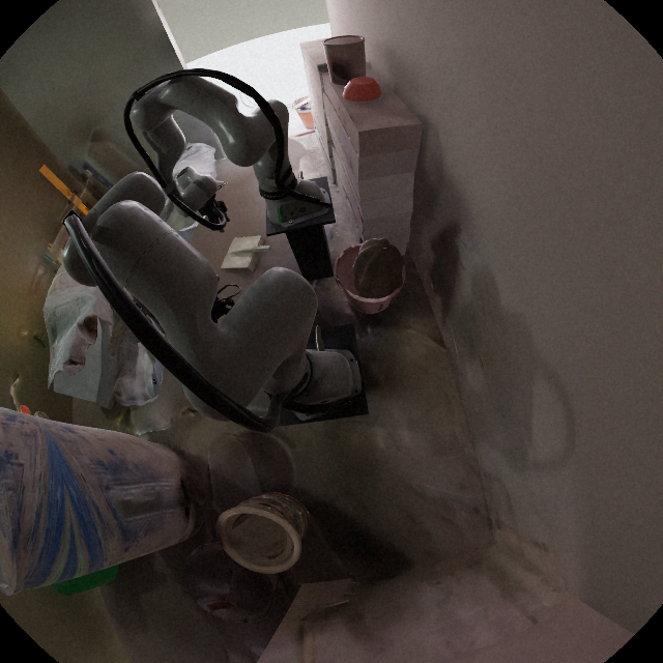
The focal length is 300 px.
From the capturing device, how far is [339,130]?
3.112 ft

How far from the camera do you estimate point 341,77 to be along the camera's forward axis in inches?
31.30

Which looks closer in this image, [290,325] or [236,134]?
[290,325]

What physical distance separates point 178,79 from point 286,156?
0.391 meters

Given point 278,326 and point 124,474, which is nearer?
point 278,326

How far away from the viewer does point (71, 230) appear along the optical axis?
0.261m

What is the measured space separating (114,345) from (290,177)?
1.351m

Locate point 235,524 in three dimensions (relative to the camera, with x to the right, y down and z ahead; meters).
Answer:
(-0.296, 0.598, 0.747)

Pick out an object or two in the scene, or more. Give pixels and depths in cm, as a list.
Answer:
- beige plastering hawk (252, 248): 138.5 cm
- red bucket (373, 306): 114.5 cm
- nested bucket (247, 551): 70.6 cm

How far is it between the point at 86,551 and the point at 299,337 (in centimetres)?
79.4

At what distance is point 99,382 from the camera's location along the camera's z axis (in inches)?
51.56

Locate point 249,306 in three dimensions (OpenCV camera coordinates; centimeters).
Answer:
(-11.3, -3.5, 39.3)

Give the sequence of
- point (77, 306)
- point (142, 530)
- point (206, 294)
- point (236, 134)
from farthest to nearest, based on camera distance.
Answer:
point (77, 306) → point (142, 530) → point (236, 134) → point (206, 294)

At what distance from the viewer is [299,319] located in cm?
41.5

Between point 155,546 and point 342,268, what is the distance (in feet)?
4.276

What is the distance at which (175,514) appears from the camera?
82.4 cm

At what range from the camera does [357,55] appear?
2.335 ft

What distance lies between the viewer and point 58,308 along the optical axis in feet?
3.385
